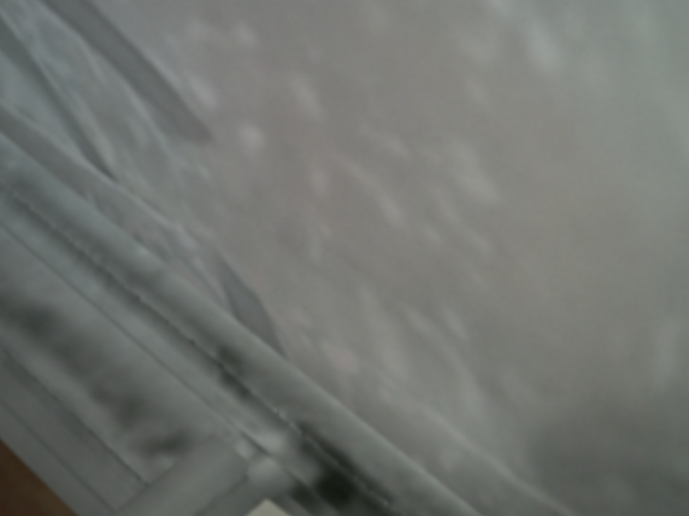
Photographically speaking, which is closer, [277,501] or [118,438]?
[277,501]

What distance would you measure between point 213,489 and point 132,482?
47 millimetres

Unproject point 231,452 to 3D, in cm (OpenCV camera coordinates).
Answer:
(-2.0, 3.5, 22.9)

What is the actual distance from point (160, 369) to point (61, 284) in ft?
0.122

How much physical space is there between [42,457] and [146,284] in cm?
5.0

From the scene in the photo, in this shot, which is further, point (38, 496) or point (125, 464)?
point (125, 464)

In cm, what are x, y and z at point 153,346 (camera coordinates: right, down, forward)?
(-4.4, 2.0, 29.2)

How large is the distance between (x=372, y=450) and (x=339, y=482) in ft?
0.037

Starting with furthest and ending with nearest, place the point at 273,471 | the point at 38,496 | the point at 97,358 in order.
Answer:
the point at 97,358
the point at 273,471
the point at 38,496

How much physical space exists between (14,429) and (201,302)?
1.94 inches

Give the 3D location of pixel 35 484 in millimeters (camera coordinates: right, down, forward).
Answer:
(-51, 37, 210)

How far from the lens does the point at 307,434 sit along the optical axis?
10.31 inches

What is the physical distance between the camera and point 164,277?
29.5 centimetres

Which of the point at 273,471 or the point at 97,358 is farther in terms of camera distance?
the point at 97,358

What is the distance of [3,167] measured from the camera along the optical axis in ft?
1.069

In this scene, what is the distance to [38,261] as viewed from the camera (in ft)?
0.989

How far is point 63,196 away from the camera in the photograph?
31.6cm

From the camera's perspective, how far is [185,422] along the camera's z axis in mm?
265

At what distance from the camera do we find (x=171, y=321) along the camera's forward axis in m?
0.286

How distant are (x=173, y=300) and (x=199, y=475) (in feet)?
0.232

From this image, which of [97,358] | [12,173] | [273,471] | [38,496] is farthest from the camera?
[12,173]

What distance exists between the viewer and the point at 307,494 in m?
0.251

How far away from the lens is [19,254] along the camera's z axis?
0.304 meters
